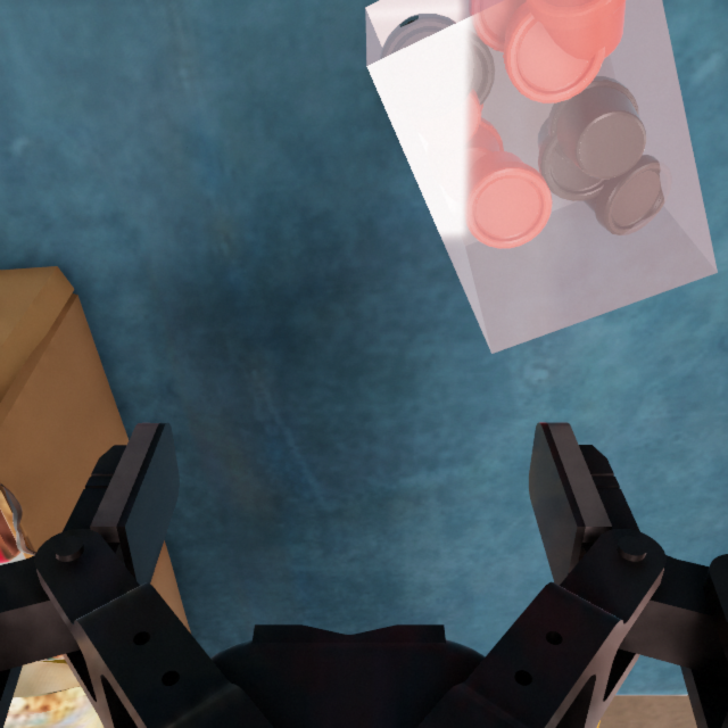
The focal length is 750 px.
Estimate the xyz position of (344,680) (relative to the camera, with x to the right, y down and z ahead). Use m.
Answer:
(-0.003, 0.048, 0.112)

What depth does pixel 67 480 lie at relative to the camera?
316mm

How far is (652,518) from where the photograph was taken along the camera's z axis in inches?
17.22

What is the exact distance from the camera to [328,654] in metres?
0.116

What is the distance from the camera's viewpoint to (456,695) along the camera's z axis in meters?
0.101

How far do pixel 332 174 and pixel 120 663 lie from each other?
9.54 inches

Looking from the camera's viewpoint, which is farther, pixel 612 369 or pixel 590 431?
pixel 590 431

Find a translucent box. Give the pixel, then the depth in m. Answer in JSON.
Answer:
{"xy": [539, 125], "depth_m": 0.217}

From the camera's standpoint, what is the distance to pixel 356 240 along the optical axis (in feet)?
1.092

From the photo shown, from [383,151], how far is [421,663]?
0.236 meters

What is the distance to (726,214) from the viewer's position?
32.6 cm

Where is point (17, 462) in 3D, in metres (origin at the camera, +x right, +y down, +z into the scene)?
(-0.126, 0.036, 0.272)

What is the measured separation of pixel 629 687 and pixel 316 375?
355 millimetres

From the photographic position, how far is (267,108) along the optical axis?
29.9 centimetres

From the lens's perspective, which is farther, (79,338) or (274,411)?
(274,411)

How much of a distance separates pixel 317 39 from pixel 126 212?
11.1cm

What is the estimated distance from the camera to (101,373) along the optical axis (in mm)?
370
